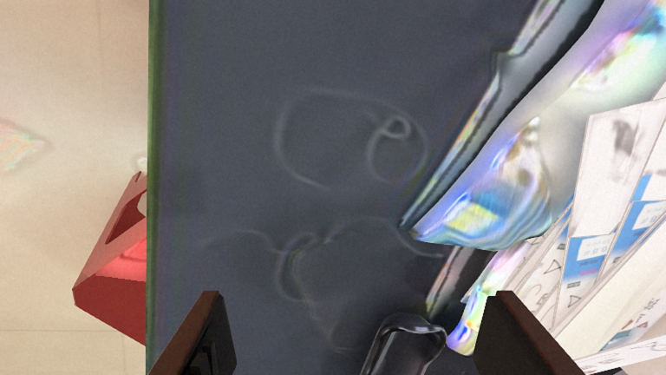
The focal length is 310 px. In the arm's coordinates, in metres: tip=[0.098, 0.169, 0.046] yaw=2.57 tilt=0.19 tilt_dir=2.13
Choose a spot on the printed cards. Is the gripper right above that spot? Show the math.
Printed cards: at (655, 202)
Where the gripper would land: (314, 178)
Gap right in the image ≈ 0.192 m
Gap up in the image ≈ -0.011 m
Image right, in the arm's axes = (cos(yaw), sin(yaw)) = (cos(2.57), sin(2.57)) = (-0.841, 0.541)
Image up, in the arm's axes = (-sin(yaw), cos(yaw)) = (-0.541, -0.841)
Move = gap right × image right + gap up × image up = 0.192 × (-0.841, 0.541) + (-0.011) × (-0.541, -0.841) = (-0.156, 0.113) m
Goal = tip + move = (0.098, 0.169) + (-0.156, 0.113) = (-0.058, 0.282) m
Length of the move = √((-0.156)² + 0.113²) = 0.193 m
Lined up (within 0.02 m)? 0.193 ≥ 0.02, so no
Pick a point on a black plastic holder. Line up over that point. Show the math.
Black plastic holder: at (406, 355)
Where the gripper would land: (314, 178)
Gap right in the image ≈ 0.072 m
Gap up in the image ≈ -0.168 m
Image right, in the arm's axes = (cos(yaw), sin(yaw)) = (cos(2.57), sin(2.57)) = (-0.841, 0.541)
Image up, in the arm's axes = (-sin(yaw), cos(yaw)) = (-0.541, -0.841)
Move = gap right × image right + gap up × image up = 0.072 × (-0.841, 0.541) + (-0.168) × (-0.541, -0.841) = (0.030, 0.180) m
Goal = tip + move = (0.098, 0.169) + (0.030, 0.180) = (0.128, 0.349) m
Length of the move = √(0.030² + 0.180²) = 0.182 m
Lined up to begin with (within 0.02 m)? 0.182 ≥ 0.02, so no
